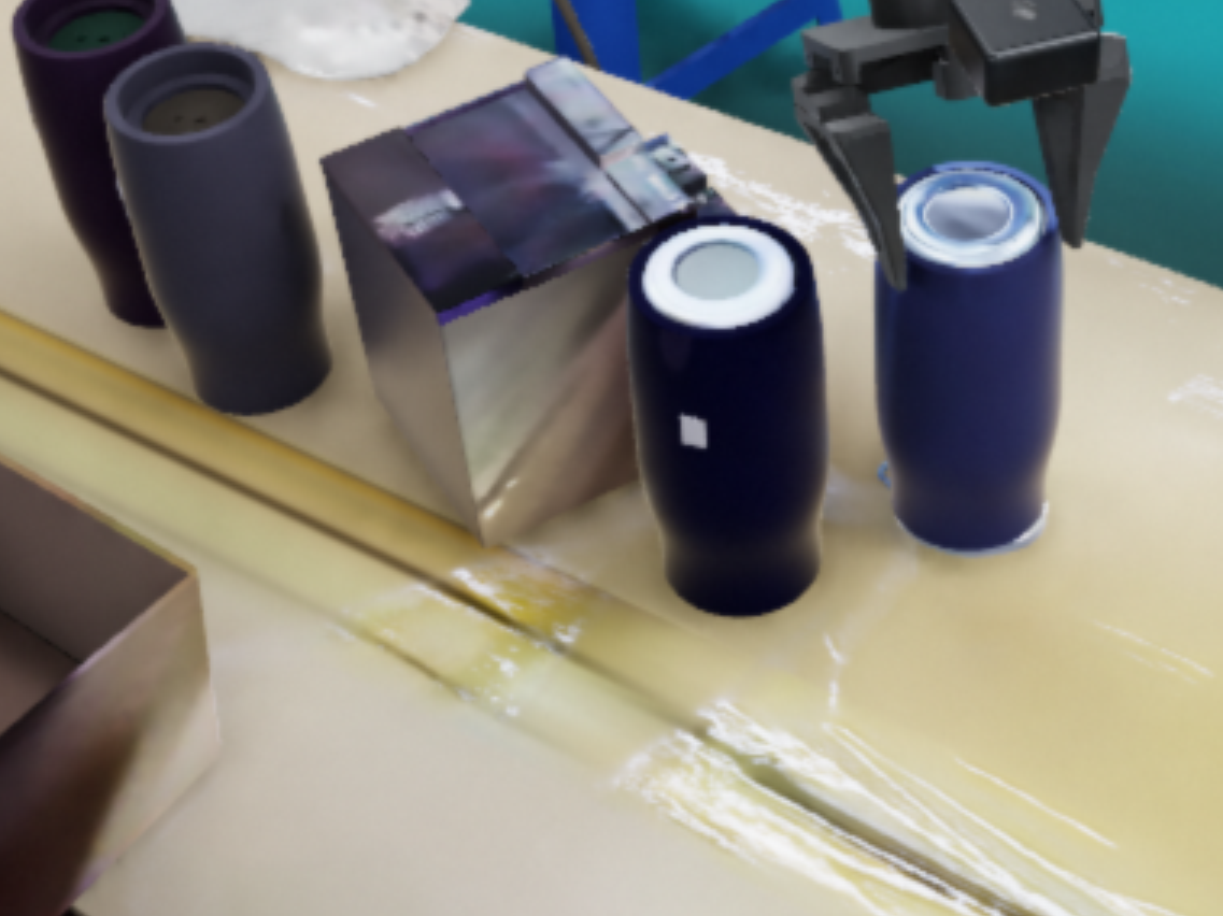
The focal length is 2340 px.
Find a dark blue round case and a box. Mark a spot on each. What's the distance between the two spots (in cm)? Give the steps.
Dark blue round case: pixel (940, 424), depth ≈ 97.1 cm
Box: pixel (537, 366), depth ≈ 100.7 cm
Offset across the image ≈ 17.1 cm
Depth offset = 100.7 − 97.1 = 3.6 cm
Total distance = √(offset across the image² + depth offset²) = √(17.1² + 3.6²) = 17.5 cm
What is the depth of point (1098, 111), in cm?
87.8
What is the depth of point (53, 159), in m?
1.120
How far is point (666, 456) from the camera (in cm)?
95.9
